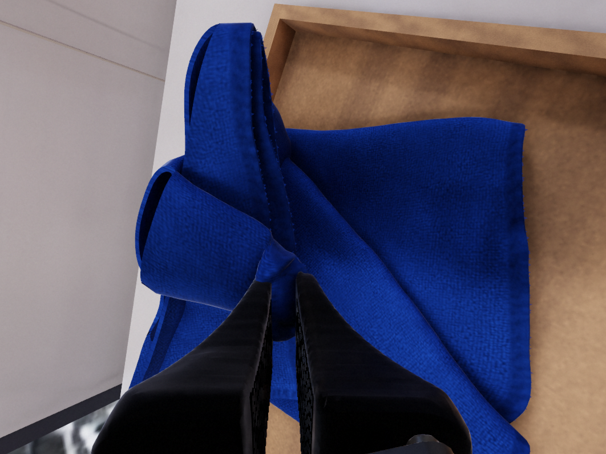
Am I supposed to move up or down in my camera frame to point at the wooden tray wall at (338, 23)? up
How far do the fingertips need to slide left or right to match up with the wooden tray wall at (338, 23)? right by 1.1 inches
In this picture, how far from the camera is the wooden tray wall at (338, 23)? 6.6 inches
